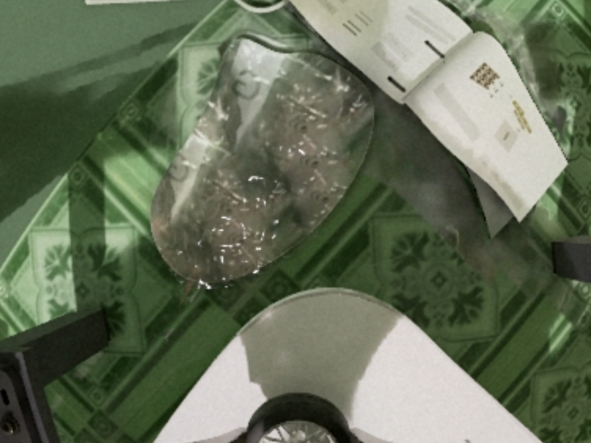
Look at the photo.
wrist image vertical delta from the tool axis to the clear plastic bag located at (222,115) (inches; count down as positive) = -8.3
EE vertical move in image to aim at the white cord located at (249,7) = up
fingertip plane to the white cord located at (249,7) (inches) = 10.5
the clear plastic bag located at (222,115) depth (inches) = 17.1
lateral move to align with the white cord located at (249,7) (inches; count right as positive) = -2.6
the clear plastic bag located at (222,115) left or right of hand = left
